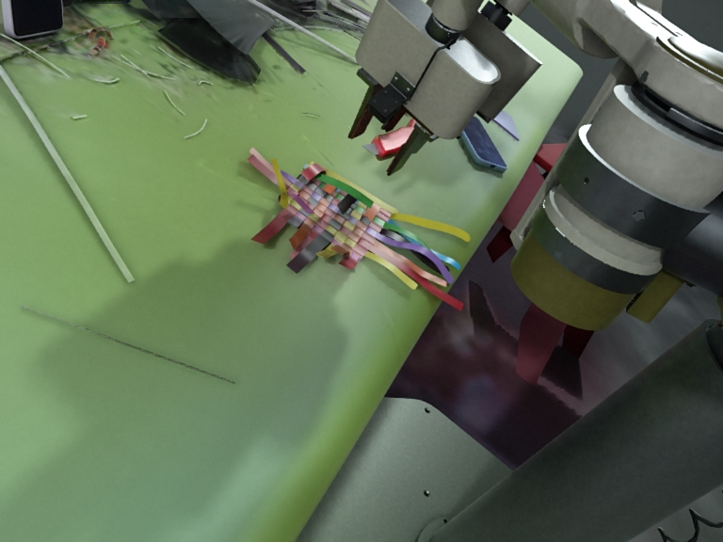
Seen from the camera, the phone at (477, 146) lies further off than the long thin stick at (79, 195) by about 56.8 cm.
The multicoloured woven mat at (361, 232) lies at roughly 87.0 cm from the camera.
From where the picture was taken, point (548, 296) is about 36.8 cm away.
